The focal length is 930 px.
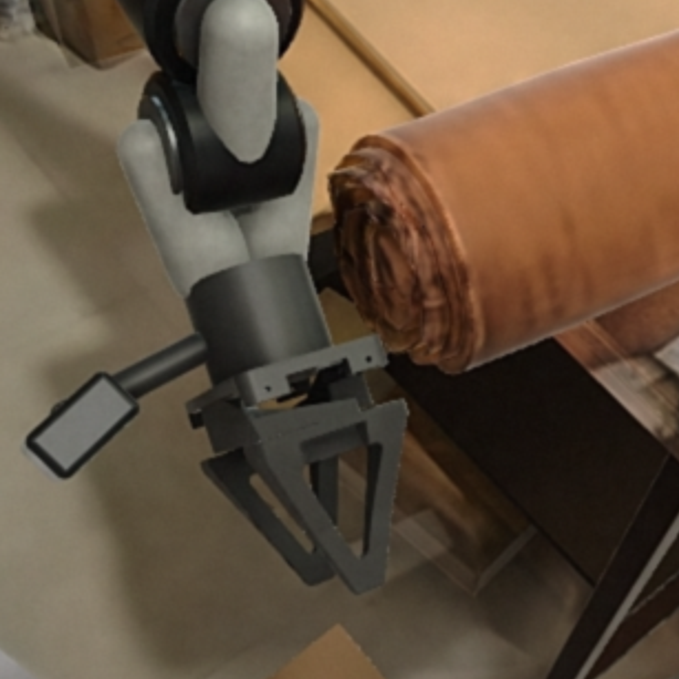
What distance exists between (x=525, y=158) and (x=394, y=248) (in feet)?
0.312

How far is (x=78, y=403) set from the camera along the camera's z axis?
0.368 meters

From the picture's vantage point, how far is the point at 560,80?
48.8 centimetres

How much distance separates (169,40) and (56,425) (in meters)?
0.149

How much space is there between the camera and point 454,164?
0.446 meters

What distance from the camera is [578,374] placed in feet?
4.014

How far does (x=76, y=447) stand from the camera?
364 millimetres

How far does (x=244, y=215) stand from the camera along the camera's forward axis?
41.0cm

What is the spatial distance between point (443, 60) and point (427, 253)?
9.92 inches

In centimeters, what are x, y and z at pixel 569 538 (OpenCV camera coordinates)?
(27.2, 23.5, 107.0)

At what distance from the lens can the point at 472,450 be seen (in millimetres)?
1149

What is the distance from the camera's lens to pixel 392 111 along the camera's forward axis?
626mm

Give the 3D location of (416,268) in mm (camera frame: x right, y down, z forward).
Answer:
(38, -33, 449)

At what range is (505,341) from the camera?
0.471 metres

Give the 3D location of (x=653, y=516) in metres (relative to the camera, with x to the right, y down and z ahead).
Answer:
(0.221, 0.124, 0.633)
